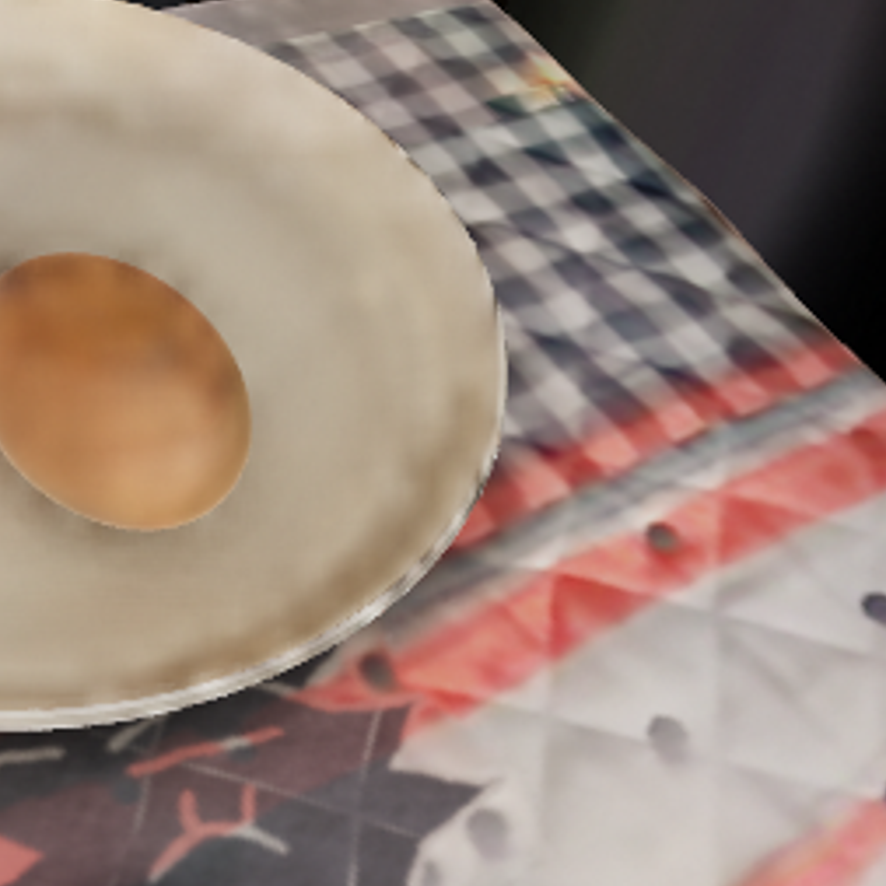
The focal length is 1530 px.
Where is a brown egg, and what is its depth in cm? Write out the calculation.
Location: (85, 383)
Endpoints: (23, 476), (193, 305)
Apparent size = sqrt((193 - 23)^2 + (476 - 305)^2) = 241 px
True size: about 4.2 cm
Distance from the camera = focal length * true size / apparent size = 1530 * 4.2 / 241 = 26.7 cm
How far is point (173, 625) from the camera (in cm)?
27.3
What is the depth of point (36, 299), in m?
0.263
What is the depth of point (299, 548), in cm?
29.0
